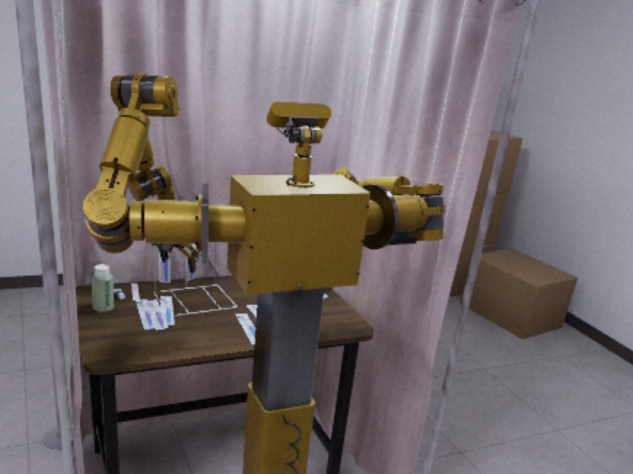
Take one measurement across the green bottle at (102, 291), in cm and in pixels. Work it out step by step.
True size ≈ 12.2 cm
Edge pixels: (102, 278), (102, 312)
Size in pixels = 312 − 278 = 34 px
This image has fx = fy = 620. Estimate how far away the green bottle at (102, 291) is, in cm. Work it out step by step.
Depth = focal length × true size ÷ size in pixels = 620 × 12.2 ÷ 34 = 222.5 cm
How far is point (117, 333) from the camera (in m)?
2.031
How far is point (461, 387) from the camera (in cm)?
337.7
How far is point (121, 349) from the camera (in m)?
1.944
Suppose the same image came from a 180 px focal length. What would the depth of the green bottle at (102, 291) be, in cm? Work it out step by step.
Depth = focal length × true size ÷ size in pixels = 180 × 12.2 ÷ 34 = 64.6 cm
